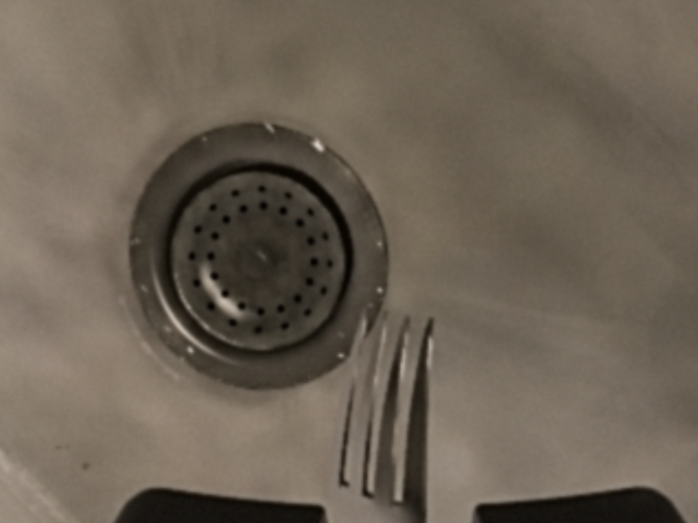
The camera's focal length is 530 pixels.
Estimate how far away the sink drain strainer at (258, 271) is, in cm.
23.5
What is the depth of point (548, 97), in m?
0.200
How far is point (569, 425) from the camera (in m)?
0.212
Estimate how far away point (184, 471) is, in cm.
20.5
